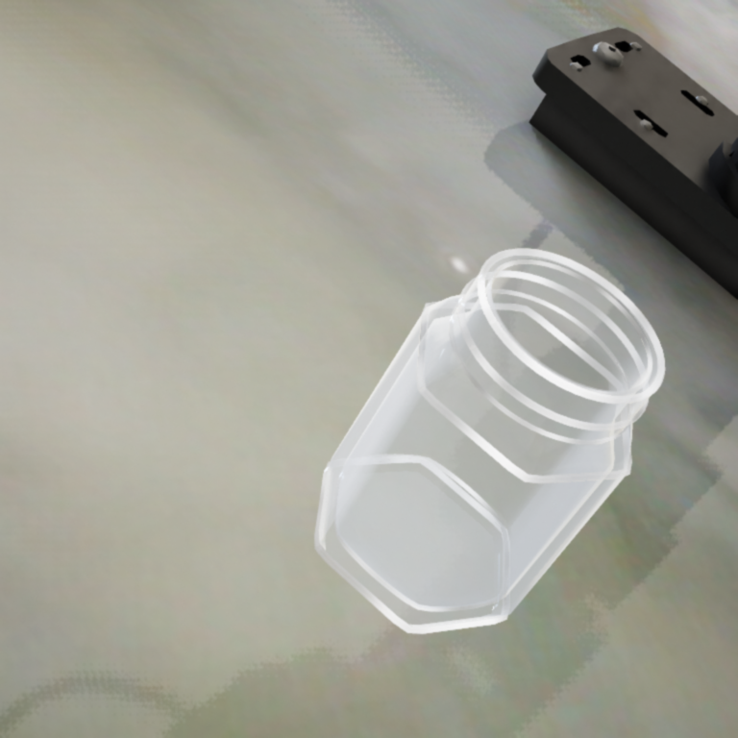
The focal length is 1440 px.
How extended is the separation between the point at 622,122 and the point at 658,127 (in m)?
0.019

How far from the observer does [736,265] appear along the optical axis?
48.8 centimetres

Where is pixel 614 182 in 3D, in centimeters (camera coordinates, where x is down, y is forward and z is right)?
(-6.6, 50.5, 8.6)

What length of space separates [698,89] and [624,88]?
4.4 centimetres

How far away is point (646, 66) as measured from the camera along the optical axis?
1.758 ft

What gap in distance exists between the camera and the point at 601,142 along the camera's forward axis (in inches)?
19.80

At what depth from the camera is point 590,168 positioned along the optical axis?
0.509 m

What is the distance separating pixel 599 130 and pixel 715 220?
0.169 ft

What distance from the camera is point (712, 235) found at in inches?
19.29

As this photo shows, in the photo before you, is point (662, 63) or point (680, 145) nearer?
point (680, 145)

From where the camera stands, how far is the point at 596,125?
0.499m

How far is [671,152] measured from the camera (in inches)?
19.44

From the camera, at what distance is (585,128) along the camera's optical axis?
1.656ft

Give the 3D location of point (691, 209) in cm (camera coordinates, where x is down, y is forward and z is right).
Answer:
(-5.4, 48.9, 10.9)

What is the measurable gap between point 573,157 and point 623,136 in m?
0.023
